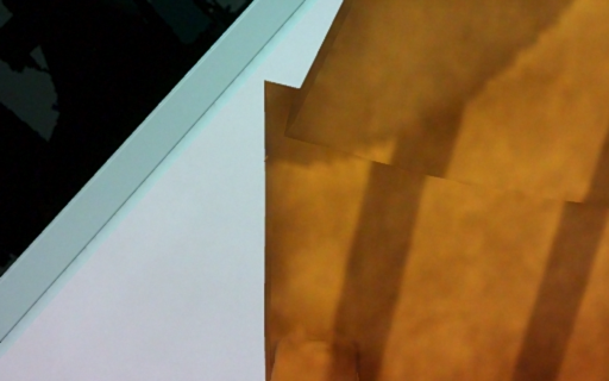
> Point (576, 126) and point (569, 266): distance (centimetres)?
Approx. 1.9 centimetres.
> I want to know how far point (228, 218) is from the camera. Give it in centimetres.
Approx. 48.5 centimetres.
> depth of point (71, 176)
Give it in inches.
Approx. 19.5 inches.
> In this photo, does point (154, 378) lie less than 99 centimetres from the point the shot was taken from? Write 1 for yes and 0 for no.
1
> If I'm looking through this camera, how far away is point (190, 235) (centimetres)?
Approx. 47.6 centimetres.
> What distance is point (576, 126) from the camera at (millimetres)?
Approx. 92 millimetres.
